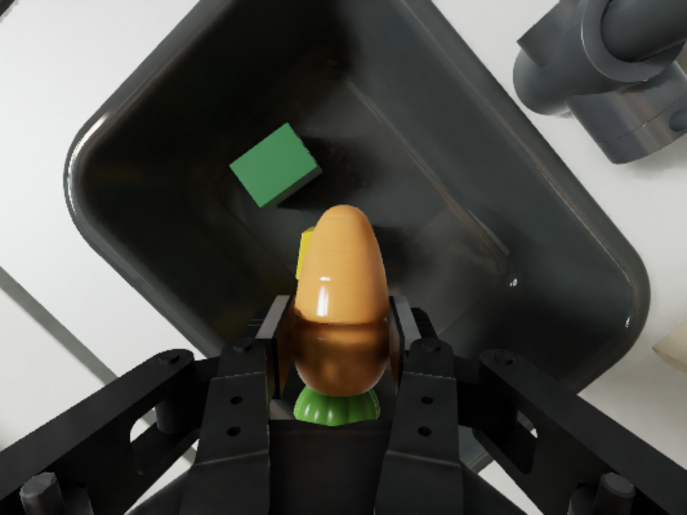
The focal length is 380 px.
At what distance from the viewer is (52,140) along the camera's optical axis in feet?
0.553

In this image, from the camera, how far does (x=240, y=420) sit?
72mm

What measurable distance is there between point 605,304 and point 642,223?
4.2 cm

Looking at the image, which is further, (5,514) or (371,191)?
(371,191)

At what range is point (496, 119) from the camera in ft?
0.523

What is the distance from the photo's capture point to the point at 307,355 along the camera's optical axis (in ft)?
0.432

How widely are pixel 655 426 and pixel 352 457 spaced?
0.643 feet

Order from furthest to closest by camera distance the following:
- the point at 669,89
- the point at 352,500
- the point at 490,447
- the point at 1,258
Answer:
the point at 1,258
the point at 669,89
the point at 490,447
the point at 352,500

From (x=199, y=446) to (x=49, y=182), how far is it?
0.164 metres

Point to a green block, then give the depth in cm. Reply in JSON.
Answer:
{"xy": [284, 159], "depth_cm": 19.0}

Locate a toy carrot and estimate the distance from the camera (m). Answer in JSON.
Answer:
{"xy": [352, 295], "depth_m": 0.128}

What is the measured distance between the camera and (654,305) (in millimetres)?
174

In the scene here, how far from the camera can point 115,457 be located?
3.22 inches

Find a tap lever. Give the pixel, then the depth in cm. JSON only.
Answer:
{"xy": [667, 128], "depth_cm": 12.4}

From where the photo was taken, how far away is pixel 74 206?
6.61 inches

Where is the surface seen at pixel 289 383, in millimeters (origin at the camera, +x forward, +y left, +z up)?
(192, 28, -64)

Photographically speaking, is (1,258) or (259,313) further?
(1,258)

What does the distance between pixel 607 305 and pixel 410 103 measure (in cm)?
14.4

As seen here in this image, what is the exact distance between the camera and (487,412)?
0.099 metres

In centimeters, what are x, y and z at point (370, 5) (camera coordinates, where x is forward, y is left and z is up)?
(16.7, -1.2, 11.2)
